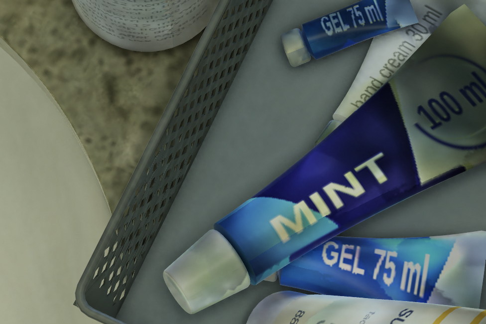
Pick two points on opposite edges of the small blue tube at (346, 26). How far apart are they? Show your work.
True size ≈ 5.0 cm
Edges: (284, 50), (411, 3)
Size in the image = √((411 − 284)² + (50 − 3)²) = 135 px
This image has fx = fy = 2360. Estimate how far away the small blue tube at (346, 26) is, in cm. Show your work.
Depth = focal length × true size ÷ size in the image = 2360 × 5.0 ÷ 135 = 87.4 cm
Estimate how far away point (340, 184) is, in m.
0.834
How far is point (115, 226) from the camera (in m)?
0.818
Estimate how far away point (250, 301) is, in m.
0.867
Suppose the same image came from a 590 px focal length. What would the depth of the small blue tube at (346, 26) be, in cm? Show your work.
Depth = focal length × true size ÷ size in the image = 590 × 5.0 ÷ 135 = 21.9 cm
